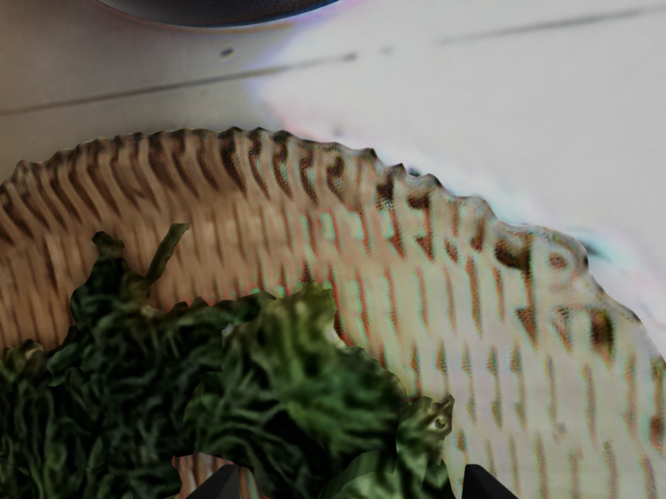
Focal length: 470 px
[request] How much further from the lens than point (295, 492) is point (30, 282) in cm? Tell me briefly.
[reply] About 4.9 cm further away.
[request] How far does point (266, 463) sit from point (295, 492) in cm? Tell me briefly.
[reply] Around 1.9 cm, point to point.
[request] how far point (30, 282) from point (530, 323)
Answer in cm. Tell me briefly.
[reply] Best guess: 26.4 cm.
